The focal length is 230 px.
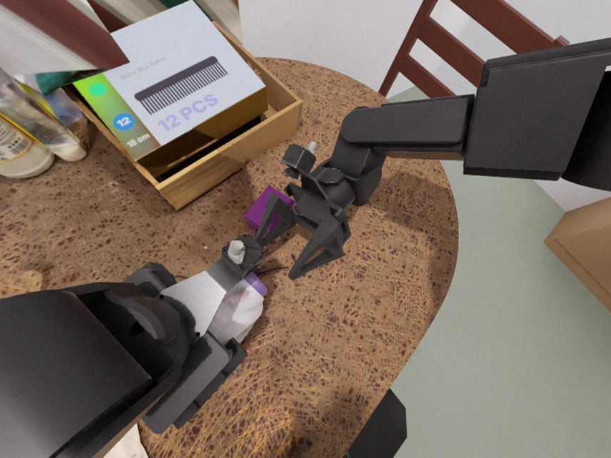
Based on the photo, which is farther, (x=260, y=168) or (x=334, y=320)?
(x=260, y=168)

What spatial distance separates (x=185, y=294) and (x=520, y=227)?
2.08 m

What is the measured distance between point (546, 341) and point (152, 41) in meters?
2.12

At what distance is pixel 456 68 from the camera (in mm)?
734

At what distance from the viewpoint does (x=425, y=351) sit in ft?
3.75

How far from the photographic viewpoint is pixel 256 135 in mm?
462

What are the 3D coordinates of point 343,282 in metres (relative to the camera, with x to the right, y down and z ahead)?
(0.079, 0.107, 0.456)

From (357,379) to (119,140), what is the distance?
554mm

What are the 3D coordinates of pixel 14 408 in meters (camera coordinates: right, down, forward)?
(-0.090, 0.056, 0.078)

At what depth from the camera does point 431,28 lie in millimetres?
722

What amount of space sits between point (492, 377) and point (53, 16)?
187.9 cm

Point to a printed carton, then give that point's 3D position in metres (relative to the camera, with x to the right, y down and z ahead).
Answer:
[182, 47], at (-0.212, -0.318, 0.417)

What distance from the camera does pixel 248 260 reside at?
18.5cm

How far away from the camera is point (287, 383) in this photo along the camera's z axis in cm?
38.6

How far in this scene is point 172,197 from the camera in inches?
16.51

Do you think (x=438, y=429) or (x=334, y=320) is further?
(x=438, y=429)

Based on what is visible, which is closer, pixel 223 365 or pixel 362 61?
pixel 223 365

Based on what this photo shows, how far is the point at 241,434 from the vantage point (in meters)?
0.36
